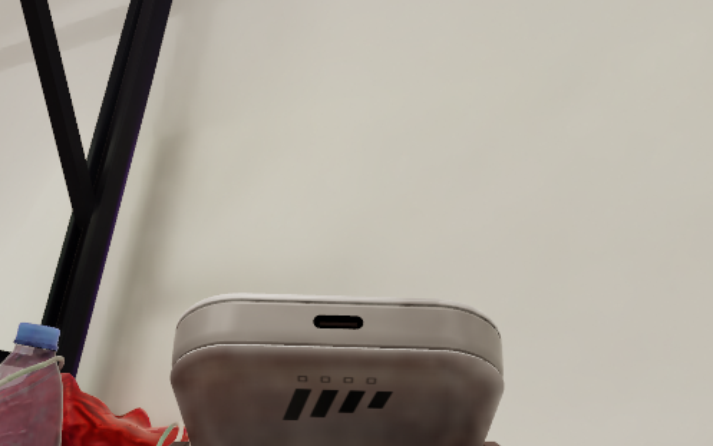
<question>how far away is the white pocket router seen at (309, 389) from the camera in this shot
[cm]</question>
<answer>11.5</answer>
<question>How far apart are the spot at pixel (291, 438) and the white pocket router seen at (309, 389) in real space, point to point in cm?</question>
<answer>1.9</answer>
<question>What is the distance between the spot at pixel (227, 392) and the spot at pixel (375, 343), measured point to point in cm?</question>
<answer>2.8</answer>
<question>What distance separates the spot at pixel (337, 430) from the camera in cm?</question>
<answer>12.5</answer>
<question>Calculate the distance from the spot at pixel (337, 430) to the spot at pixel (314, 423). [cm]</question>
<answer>0.5</answer>
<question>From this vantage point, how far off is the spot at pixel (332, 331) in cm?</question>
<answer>11.2</answer>
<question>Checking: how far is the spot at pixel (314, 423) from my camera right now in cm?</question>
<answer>12.4</answer>
